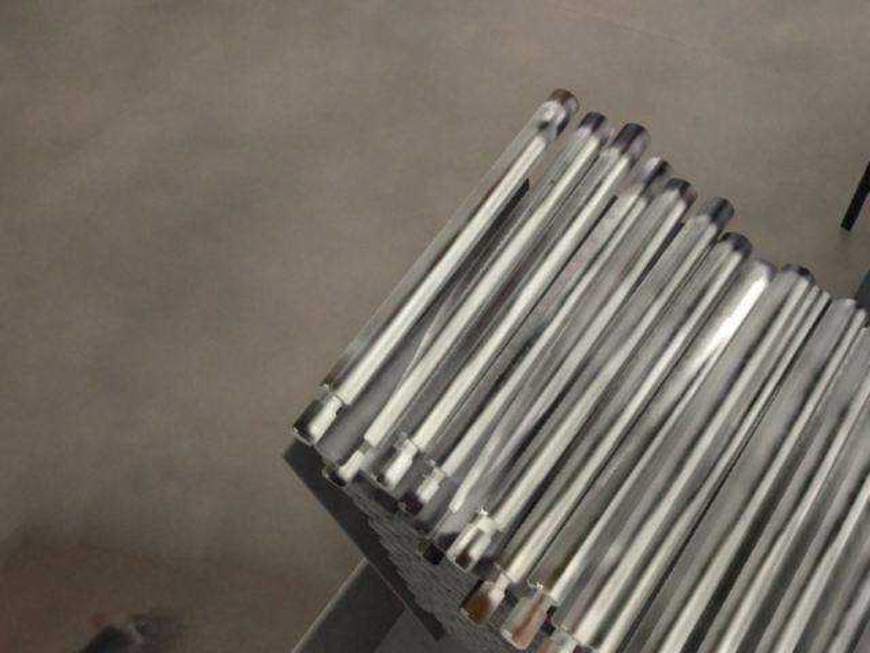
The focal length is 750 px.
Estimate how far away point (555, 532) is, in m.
0.240
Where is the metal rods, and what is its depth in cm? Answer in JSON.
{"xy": [446, 252], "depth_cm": 26.2}
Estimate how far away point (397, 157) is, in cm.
188.6
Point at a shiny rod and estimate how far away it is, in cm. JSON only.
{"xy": [552, 504], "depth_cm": 23.9}
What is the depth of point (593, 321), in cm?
26.5
